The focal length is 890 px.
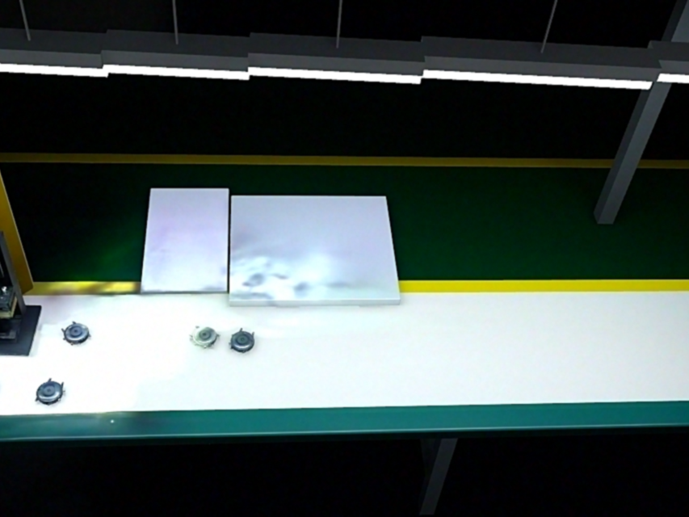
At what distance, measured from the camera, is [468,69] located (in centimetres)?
129.5

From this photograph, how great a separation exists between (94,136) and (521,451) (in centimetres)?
150.4

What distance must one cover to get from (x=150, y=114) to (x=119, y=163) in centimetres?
20.2

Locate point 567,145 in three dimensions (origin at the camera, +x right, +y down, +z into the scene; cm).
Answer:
(60.8, -30.7, 243.1)

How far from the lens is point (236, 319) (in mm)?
1950

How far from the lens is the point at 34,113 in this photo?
2.360 meters

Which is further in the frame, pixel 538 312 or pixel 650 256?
pixel 650 256

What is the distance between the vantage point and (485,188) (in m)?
2.299

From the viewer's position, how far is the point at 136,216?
2143 mm

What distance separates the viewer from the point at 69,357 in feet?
6.076

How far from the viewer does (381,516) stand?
2.471m

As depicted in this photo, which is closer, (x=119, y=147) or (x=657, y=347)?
(x=657, y=347)

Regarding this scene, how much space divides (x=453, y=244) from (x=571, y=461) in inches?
35.01

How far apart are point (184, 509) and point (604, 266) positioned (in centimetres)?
129.0

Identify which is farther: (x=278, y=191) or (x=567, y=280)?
(x=278, y=191)

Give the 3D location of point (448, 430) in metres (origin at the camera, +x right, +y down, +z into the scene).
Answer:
(0.210, 0.348, 1.801)

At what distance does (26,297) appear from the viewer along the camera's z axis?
1948mm
